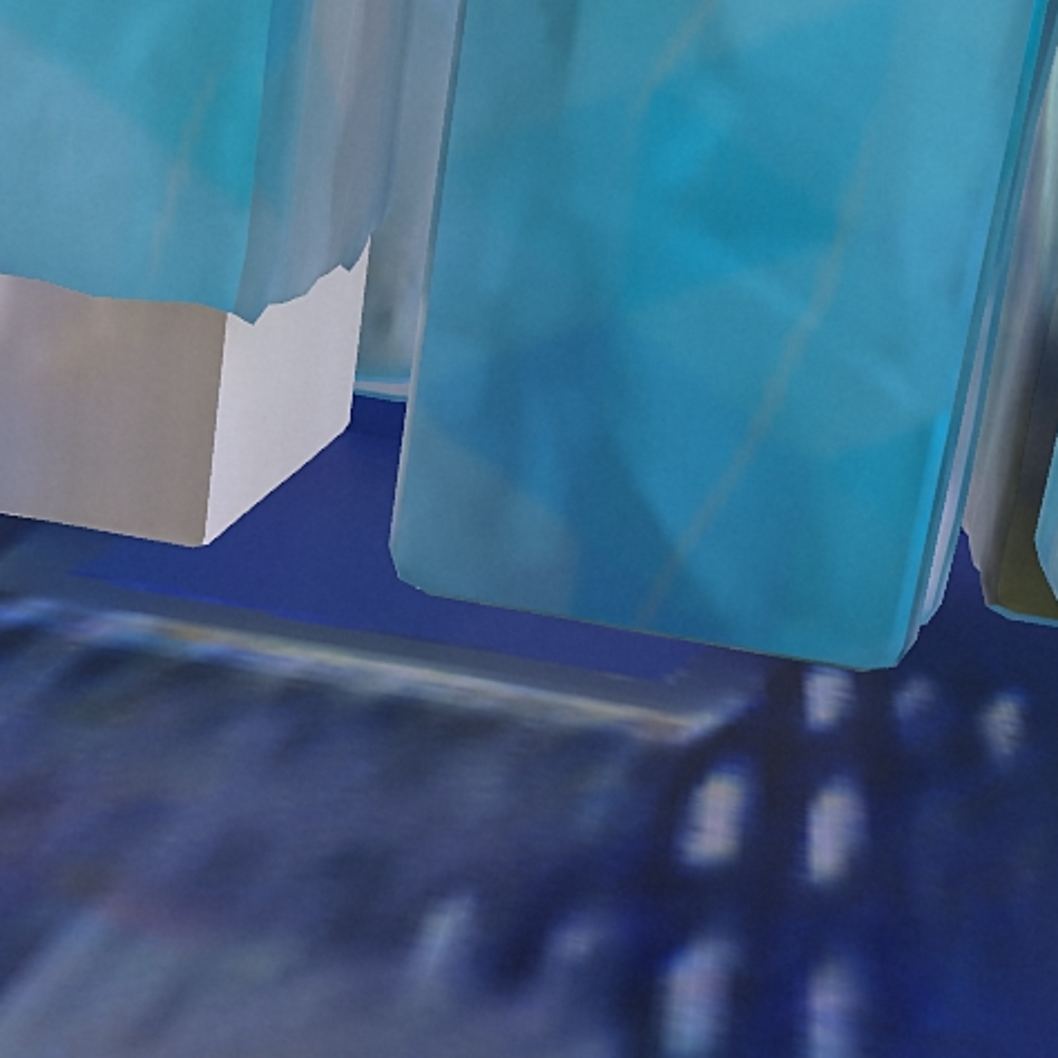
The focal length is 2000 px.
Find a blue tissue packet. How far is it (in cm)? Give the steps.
Location: (753, 286)
Endpoints: (431, 220), (981, 318)
Size in the image = sqrt((981 - 431)^2 + (318 - 220)^2) = 559 px
Physical size: about 6.7 cm
Depth = focal length * physical size / size in the image = 2000 * 6.7 / 559 = 24.0 cm
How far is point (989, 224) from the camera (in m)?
0.233
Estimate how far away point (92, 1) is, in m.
0.240
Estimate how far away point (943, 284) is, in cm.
23.4
